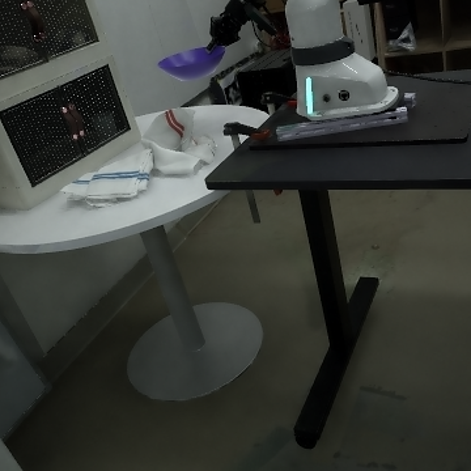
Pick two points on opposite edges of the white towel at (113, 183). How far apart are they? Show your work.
Physical size ≈ 20.9 cm
Edges: (73, 200), (152, 168)
Apparent size = √((152 − 73)² + (200 − 168)²) = 85 px
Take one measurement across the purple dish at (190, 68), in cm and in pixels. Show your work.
Physical size ≈ 16.8 cm
Edges: (163, 71), (222, 57)
Apparent size = √((222 − 163)² + (71 − 57)²) = 61 px
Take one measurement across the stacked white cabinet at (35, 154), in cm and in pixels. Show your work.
Physical size ≈ 26.8 cm
Edges: (19, 95), (48, 198)
Apparent size = √((48 − 19)² + (198 − 95)²) = 107 px
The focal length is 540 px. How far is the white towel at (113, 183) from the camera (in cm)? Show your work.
Depth = focal length × physical size / apparent size = 540 × 20.9 / 85 = 132.8 cm
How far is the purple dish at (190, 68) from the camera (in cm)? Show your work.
Depth = focal length × physical size / apparent size = 540 × 16.8 / 61 = 148.7 cm
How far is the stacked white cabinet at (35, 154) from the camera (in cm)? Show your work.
Depth = focal length × physical size / apparent size = 540 × 26.8 / 107 = 135.3 cm
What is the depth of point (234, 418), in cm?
162.3
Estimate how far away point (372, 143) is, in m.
1.06
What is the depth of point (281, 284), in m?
2.18
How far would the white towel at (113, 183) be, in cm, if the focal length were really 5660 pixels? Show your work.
Depth = focal length × physical size / apparent size = 5660 × 20.9 / 85 = 1391.7 cm
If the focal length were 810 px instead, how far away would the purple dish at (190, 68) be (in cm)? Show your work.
Depth = focal length × physical size / apparent size = 810 × 16.8 / 61 = 223.1 cm
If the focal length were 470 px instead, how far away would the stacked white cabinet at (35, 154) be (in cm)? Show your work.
Depth = focal length × physical size / apparent size = 470 × 26.8 / 107 = 117.7 cm
